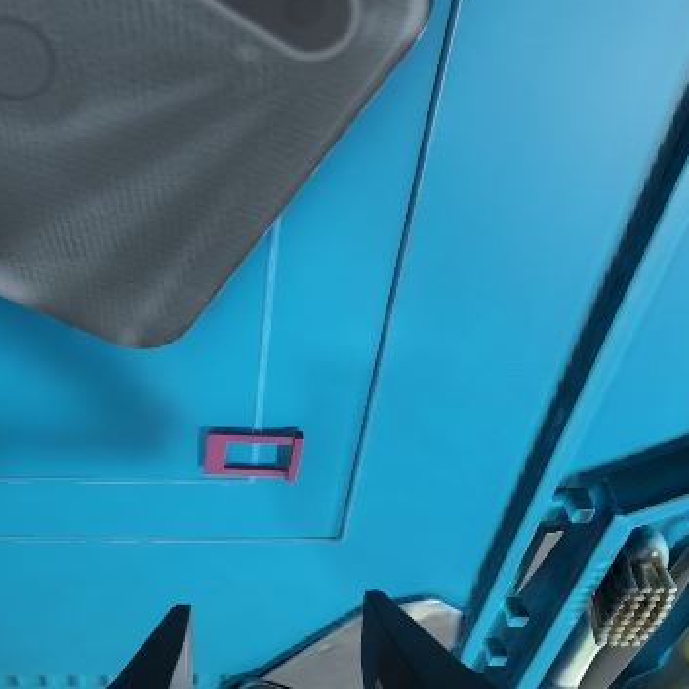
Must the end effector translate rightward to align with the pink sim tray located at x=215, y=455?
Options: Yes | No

No

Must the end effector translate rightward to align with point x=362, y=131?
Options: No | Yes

Yes

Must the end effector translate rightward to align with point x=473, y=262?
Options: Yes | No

Yes

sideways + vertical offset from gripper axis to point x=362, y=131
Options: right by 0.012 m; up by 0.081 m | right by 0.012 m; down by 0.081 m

right by 0.012 m; up by 0.081 m

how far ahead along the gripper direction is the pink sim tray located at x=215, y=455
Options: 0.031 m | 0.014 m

0.031 m

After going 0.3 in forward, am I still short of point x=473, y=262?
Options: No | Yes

Yes

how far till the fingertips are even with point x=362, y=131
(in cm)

0.9 cm

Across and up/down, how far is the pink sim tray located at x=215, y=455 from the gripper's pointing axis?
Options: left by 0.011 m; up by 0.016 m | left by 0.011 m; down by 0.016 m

left by 0.011 m; up by 0.016 m

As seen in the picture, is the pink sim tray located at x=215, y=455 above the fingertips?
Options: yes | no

yes

